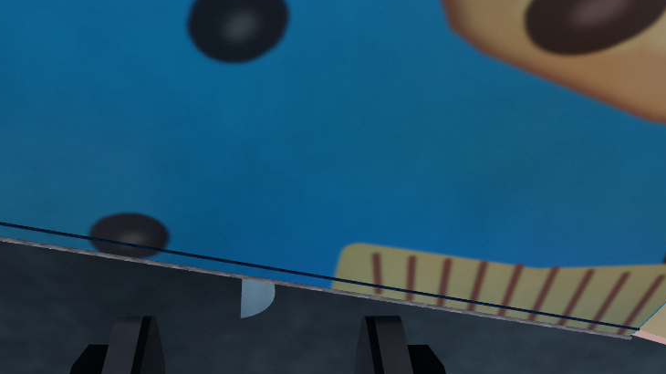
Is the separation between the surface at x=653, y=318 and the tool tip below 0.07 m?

no

